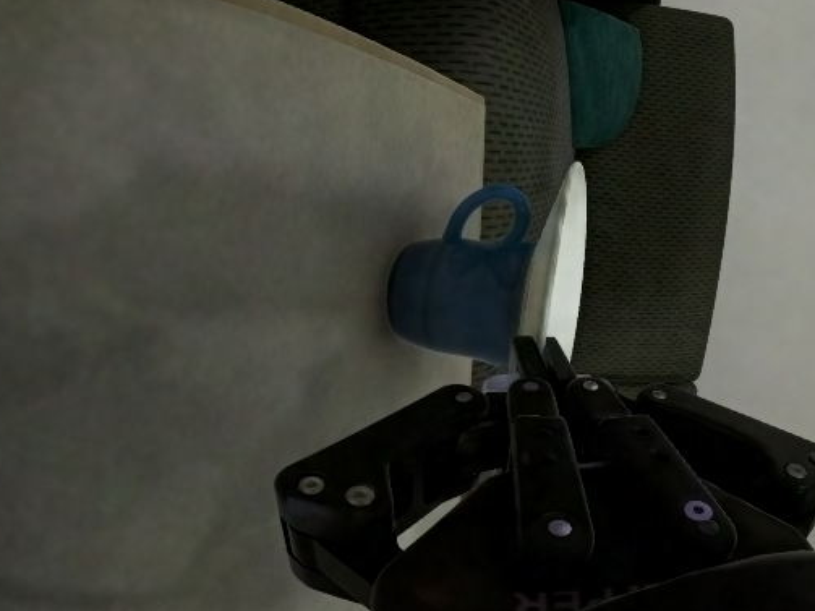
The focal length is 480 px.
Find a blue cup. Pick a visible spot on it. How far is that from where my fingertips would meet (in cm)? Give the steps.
Where the fingertips would meet: pixel (530, 360), depth ≈ 16.8 cm
Blue cup: pixel (449, 315), depth ≈ 21.3 cm
Ahead = object depth - fingertip depth = 21.3 - 16.8 = 4.5 cm
Right of the fingertips ≈ -2.6 cm
Down from the fingertips ≈ -1.3 cm
Distance = √(ahead² + right² + down²) = √(4.5² + (-2.6)² + (-1.3)²) = 5.4 cm
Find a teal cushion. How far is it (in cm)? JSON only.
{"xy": [600, 98], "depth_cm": 69.3}
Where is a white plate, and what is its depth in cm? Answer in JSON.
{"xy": [548, 263], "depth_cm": 15.7}
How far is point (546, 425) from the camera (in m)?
0.095
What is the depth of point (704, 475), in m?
0.101
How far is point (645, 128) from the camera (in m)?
0.776
